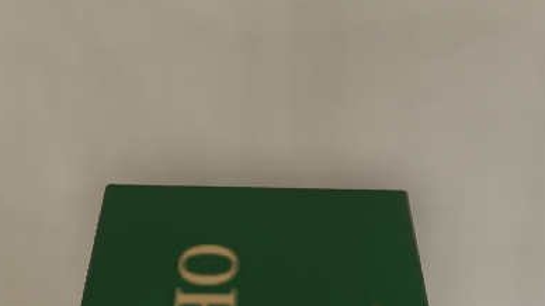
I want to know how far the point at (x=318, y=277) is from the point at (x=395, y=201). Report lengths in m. 0.015 meters
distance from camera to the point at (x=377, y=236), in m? 0.102 meters
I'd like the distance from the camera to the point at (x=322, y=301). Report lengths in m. 0.094 meters
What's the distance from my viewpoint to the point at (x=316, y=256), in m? 0.099 meters
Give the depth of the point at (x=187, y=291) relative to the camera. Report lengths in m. 0.095 meters
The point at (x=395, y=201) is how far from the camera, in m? 0.107 meters
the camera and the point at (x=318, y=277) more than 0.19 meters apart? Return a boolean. false
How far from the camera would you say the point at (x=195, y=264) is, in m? 0.098 meters
